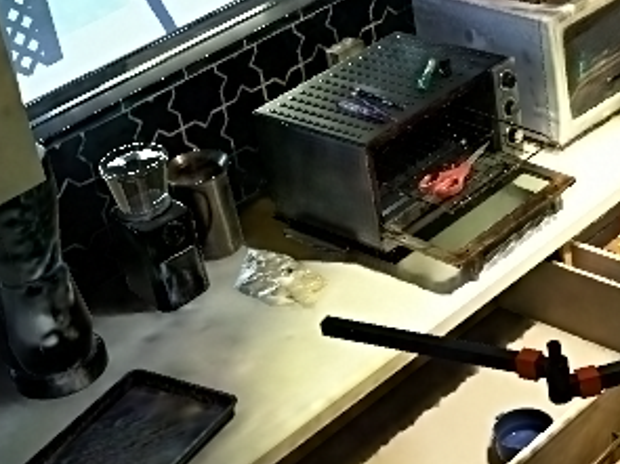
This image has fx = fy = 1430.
Comparing the surface at (x=356, y=397) with the surface at (x=591, y=127), the object at greater depth is the surface at (x=591, y=127).
Measured from the camera, the coffee grinder seen at (x=148, y=236) is 2.57 m away.
The camera is separated from the black baking tray seen at (x=141, y=446) by 2.33 m.
The range from the camera to the surface at (x=72, y=91) is 2.68 m.
